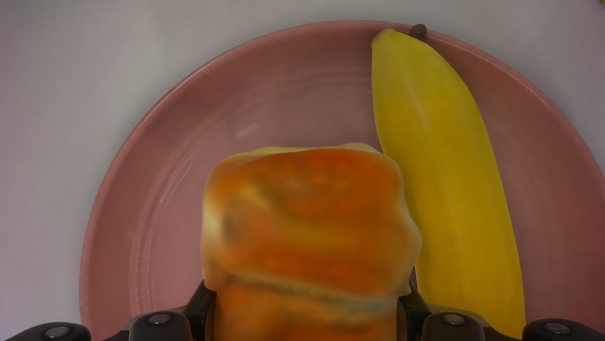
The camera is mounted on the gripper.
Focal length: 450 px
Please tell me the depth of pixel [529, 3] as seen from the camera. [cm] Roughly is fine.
18cm
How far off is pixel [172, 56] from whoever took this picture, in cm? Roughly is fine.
18cm
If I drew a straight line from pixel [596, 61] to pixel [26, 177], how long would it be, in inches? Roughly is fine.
9in
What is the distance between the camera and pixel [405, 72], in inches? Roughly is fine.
6in
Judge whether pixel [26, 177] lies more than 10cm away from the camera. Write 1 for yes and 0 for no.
1
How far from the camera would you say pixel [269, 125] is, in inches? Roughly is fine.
7in
